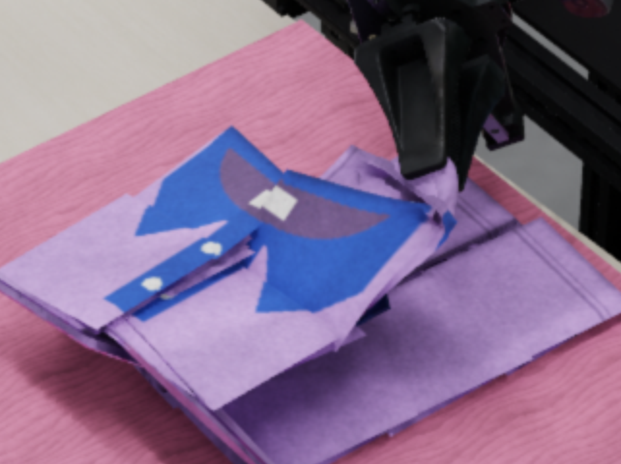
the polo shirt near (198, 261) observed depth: 124 cm
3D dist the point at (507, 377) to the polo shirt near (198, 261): 17 cm
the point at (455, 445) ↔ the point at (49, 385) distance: 20 cm
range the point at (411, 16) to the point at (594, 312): 18 cm
